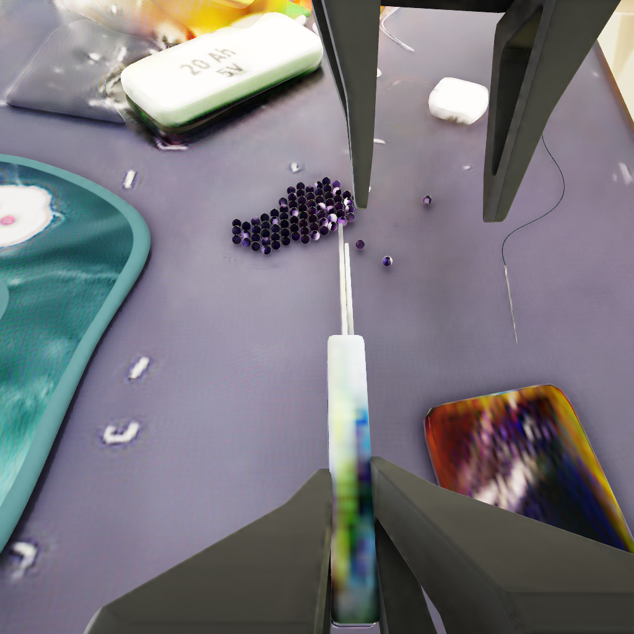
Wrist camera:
What's the camera depth reading for the pale rounded rectangular block at x=165, y=91? Report lengths in inches. Round it. Tell me briefly.
Roughly 15 in from the viewpoint.
So how far away from us is pixel x=353, y=479 in this picture? Report lengths in inches. Round it. Tell me briefly.
Roughly 4 in from the viewpoint.
Is pixel x=586, y=49 further back in the scene than pixel x=60, y=381?
No.
closer one? pixel x=573, y=10 / pixel x=46, y=77
Tell me briefly.
Should be pixel x=573, y=10.
Distance from camera to pixel x=160, y=77: does it exceed 10 in?
Yes.
